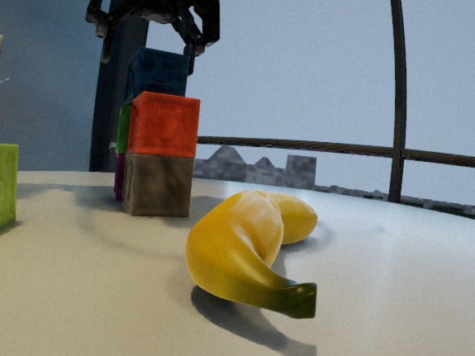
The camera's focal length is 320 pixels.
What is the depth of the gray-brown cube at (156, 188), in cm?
27.9
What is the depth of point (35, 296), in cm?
9.9
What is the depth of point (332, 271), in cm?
16.3
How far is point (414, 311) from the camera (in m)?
0.108
